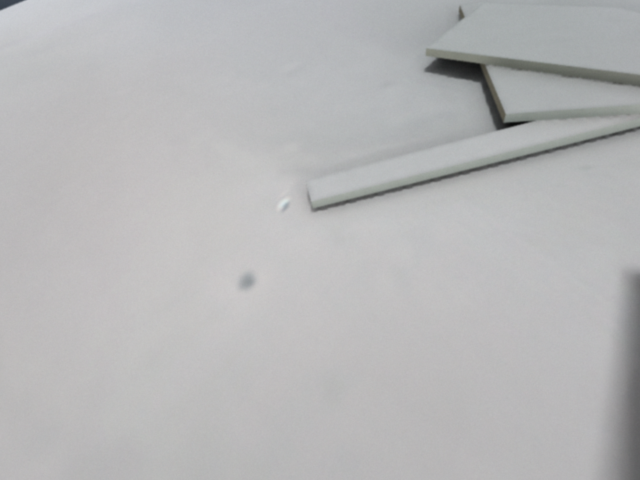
The range from the camera to the white angular panel at <519, 100> is 7.8 cm.
From the viewpoint of this photo, the narrow off-white offcut at <366, 178> is 7.3 cm away.
The image puts the surface at <546, 426> at a depth of 4.9 cm.
Straight-line distance, the white angular panel at <519, 100> to the narrow off-white offcut at <366, 178>: 4.1 cm.
